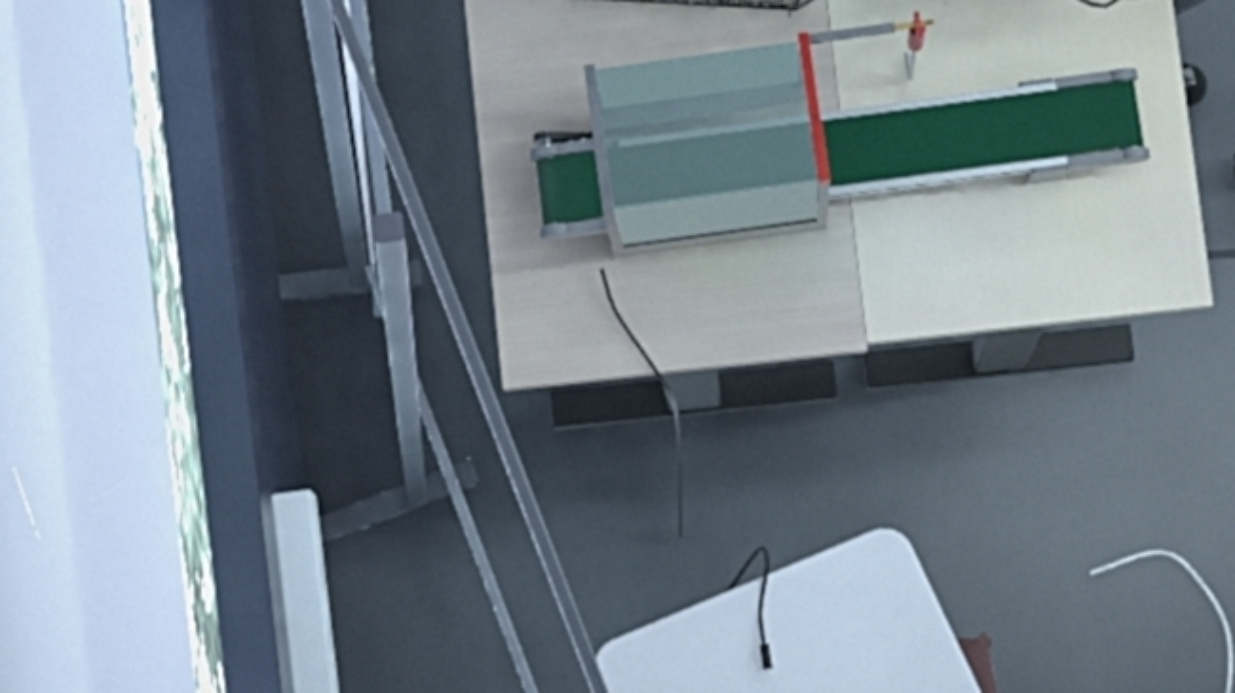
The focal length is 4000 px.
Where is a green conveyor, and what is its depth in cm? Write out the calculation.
Position in the image: (1057, 137)
Opposite edges: (978, 93), (989, 178)
Size in pixels = √((989 − 978)² + (178 − 93)²) = 86 px
Real size ≈ 10.0 cm
Distance from the camera = focal length × real size / size in pixels = 4000 × 10.0 / 86 = 465.1 cm
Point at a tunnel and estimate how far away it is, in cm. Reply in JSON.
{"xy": [665, 177], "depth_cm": 440.2}
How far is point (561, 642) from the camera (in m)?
5.382
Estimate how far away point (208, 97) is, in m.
5.005
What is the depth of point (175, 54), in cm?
501.8
